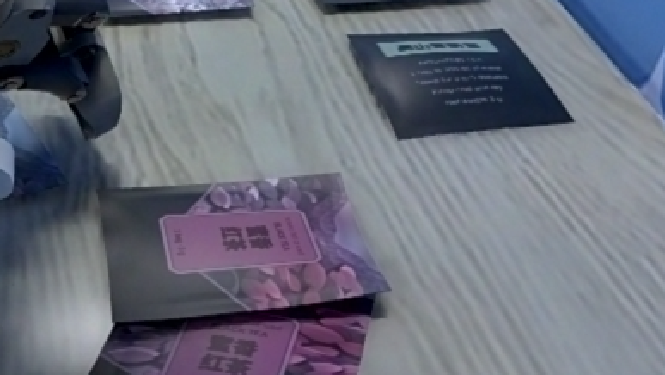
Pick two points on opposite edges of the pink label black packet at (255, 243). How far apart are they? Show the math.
Real size ≈ 8.7 cm
Edges: (106, 256), (360, 235)
Size in pixels = √((360 − 106)² + (256 − 235)²) = 255 px
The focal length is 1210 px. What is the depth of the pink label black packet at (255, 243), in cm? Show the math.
Distance = focal length × real size / size in pixels = 1210 × 8.7 / 255 = 41.3 cm
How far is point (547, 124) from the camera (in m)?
0.514
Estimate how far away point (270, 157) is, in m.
0.477
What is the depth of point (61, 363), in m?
0.373
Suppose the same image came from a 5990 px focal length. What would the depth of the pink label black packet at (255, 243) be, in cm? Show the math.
Distance = focal length × real size / size in pixels = 5990 × 8.7 / 255 = 204.4 cm
